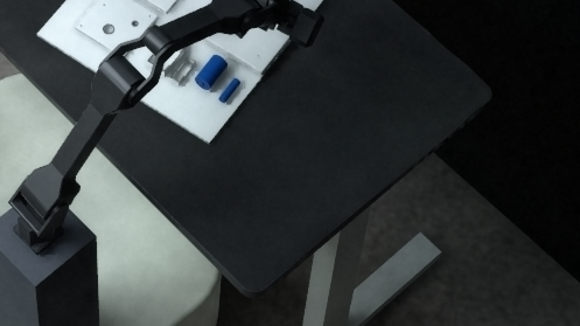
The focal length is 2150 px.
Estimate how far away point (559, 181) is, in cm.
460.1
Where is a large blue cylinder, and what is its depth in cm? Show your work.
Pixel: (215, 69)
Edge pixels: (200, 86), (222, 57)
Apparent size = sqrt((222 - 200)**2 + (86 - 57)**2) = 36 px
True size ~ 6.6 cm
Depth = focal length * true size / apparent size = 2150 * 6.6 / 36 = 394.2 cm
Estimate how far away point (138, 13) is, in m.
3.92
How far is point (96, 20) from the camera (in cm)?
391.2
